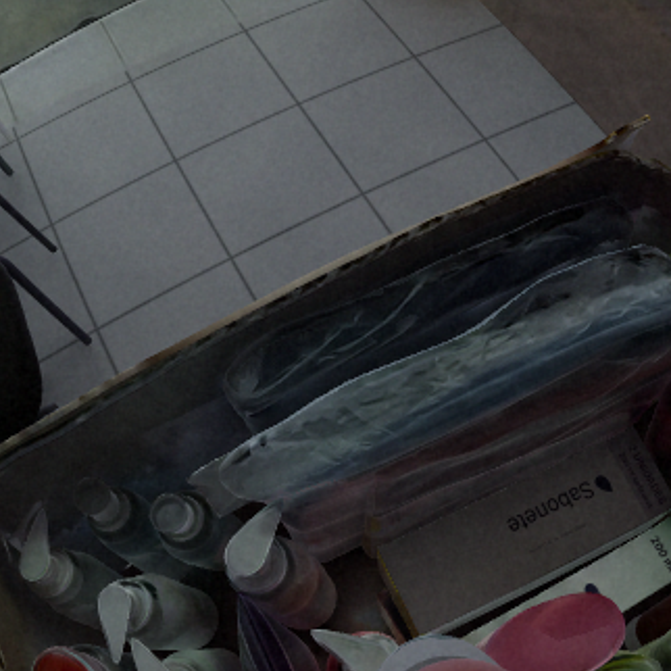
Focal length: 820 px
nearer the camera, the spot at pixel (x=586, y=405) or the spot at pixel (x=319, y=157): the spot at pixel (x=586, y=405)
the spot at pixel (x=351, y=151) ↔ the spot at pixel (x=169, y=469) distance: 1595 mm
viewer distance to the spot at pixel (x=526, y=255): 406 mm
the spot at pixel (x=307, y=388) distance to camera: 408 mm
